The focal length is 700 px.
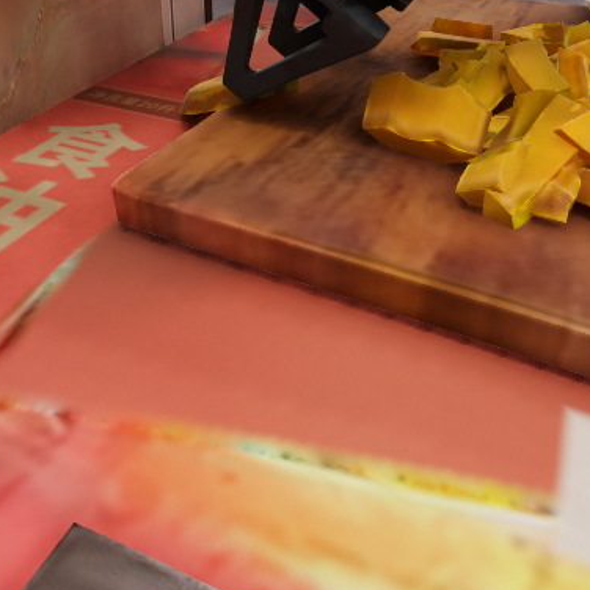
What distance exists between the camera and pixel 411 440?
0.209m

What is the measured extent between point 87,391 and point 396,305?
10.4cm

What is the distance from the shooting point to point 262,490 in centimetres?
19.2

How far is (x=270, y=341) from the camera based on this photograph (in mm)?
237

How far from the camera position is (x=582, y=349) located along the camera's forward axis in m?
0.221

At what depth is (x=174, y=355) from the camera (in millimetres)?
229

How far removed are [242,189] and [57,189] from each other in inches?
3.70

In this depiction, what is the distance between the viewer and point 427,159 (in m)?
0.302

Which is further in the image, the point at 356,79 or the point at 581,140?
the point at 356,79

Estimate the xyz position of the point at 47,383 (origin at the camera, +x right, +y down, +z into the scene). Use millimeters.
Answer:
(-76, 26, 216)

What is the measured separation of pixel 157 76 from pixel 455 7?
232 mm

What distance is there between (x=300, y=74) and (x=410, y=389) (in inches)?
5.59

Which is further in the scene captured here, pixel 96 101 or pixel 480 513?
pixel 96 101

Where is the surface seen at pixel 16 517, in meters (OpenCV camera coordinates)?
(-0.069, 0.054, 0.181)

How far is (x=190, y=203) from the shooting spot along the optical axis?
264 mm

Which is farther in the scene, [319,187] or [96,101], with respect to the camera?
[96,101]

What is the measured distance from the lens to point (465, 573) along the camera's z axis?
0.587 ft
